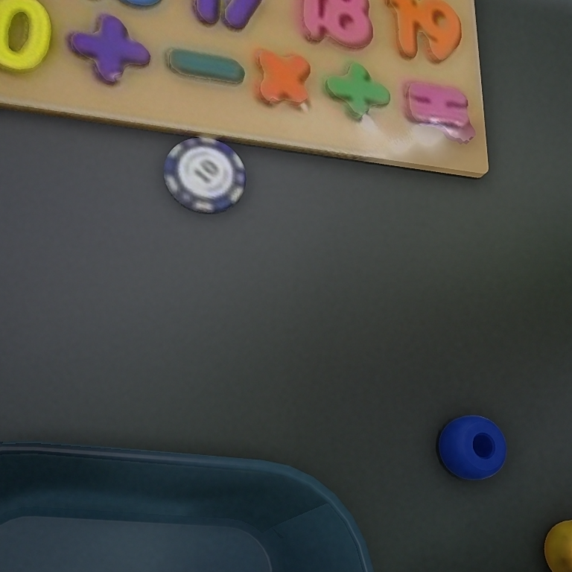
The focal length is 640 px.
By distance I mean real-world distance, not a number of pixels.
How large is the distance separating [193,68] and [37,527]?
0.710ft

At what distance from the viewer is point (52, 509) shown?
0.808 feet

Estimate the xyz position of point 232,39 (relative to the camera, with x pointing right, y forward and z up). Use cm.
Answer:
(-2.7, 33.1, 12.7)

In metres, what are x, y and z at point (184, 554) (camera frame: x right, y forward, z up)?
(-0.040, 0.255, -0.106)

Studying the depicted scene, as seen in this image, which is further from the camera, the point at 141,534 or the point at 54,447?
the point at 141,534

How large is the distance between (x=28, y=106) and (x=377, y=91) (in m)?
0.173

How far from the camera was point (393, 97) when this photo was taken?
347 millimetres

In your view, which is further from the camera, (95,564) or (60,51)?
(60,51)

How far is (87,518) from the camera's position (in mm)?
250

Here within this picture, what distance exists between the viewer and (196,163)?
30.9 cm

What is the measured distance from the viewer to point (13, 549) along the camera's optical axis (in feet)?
0.787

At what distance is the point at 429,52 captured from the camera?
361 mm

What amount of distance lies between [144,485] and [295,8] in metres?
0.255

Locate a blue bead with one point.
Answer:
(465, 439)

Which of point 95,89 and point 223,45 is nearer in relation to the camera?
point 95,89

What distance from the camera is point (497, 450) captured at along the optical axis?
0.944ft

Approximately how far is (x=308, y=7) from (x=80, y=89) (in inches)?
5.12

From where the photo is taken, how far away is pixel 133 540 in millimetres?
252
